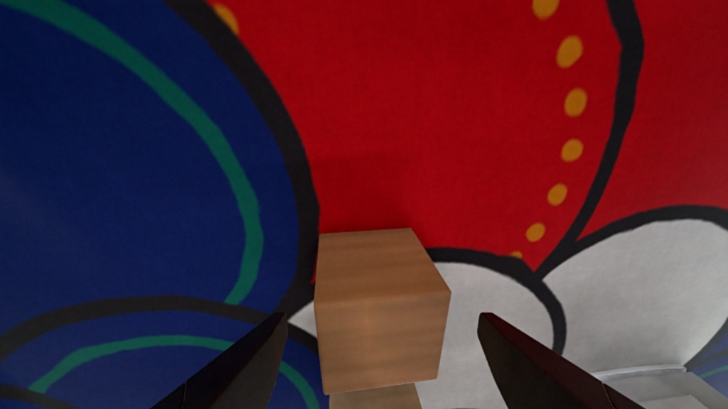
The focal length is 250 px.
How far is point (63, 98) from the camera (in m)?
0.093
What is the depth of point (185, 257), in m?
0.125
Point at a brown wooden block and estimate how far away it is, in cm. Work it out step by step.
Location: (365, 328)
Edges: (315, 315), (450, 300)
Span in pixels = sqrt((450 - 315)^2 + (315 - 300)^2) = 136 px
Physical span ≈ 4.9 cm
Depth = focal length * physical span / span in pixels = 250 * 4.9 / 136 = 9.0 cm
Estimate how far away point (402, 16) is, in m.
0.097
